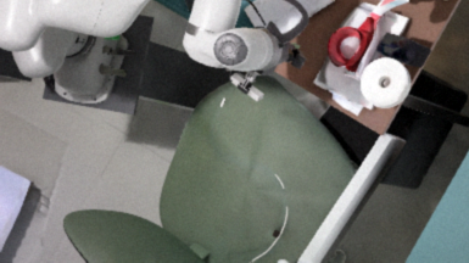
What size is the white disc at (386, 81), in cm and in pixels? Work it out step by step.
Actual size ≈ 11.0 cm
Edge pixels: (367, 100), (403, 65)
Size in the image = √((403 - 367)² + (100 - 65)²) = 50 px
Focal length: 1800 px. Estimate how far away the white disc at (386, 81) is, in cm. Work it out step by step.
Depth = focal length · actual size / size in the image = 1800 · 11.0 / 50 = 396.0 cm
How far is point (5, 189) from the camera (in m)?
4.936
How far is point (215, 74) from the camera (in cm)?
484.4
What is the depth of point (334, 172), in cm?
439.7
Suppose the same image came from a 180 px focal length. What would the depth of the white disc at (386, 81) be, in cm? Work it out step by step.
Depth = focal length · actual size / size in the image = 180 · 11.0 / 50 = 39.6 cm
